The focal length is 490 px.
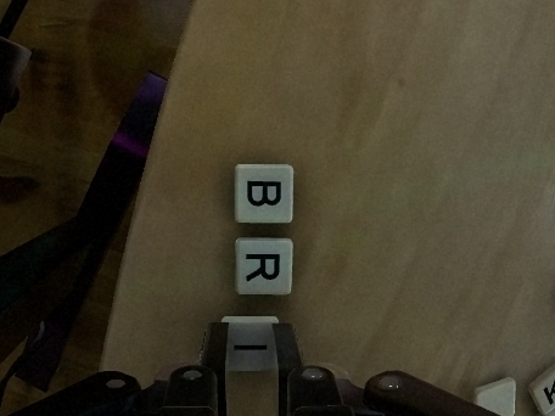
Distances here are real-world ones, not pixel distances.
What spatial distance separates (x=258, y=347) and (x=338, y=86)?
0.091 metres

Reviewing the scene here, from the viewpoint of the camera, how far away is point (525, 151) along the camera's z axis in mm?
167

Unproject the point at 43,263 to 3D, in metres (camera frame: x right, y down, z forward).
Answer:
(-0.271, 0.063, 0.515)

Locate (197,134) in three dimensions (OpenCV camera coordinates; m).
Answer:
(-0.026, -0.024, 0.157)

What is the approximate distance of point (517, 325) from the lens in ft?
0.582

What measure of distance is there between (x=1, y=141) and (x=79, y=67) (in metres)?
0.225

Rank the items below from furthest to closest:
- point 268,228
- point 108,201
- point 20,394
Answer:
1. point 20,394
2. point 108,201
3. point 268,228

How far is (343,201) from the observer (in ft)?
0.539

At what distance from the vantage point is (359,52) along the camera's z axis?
15.8cm

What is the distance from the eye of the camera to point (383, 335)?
0.567ft

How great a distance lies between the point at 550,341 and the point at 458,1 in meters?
0.141

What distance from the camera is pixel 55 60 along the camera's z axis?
0.866 metres

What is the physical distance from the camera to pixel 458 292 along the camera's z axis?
0.567 ft

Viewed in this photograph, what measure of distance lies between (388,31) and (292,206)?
69mm

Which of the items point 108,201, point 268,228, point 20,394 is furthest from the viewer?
point 20,394

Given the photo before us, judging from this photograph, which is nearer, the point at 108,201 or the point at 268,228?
the point at 268,228

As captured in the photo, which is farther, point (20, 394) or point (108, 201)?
point (20, 394)

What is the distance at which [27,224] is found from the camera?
90.4cm

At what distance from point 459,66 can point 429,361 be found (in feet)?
0.363

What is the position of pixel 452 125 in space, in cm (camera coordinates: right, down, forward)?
(6.2, -2.9, 16.4)

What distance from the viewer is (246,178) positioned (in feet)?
0.509

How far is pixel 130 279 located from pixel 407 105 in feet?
0.371
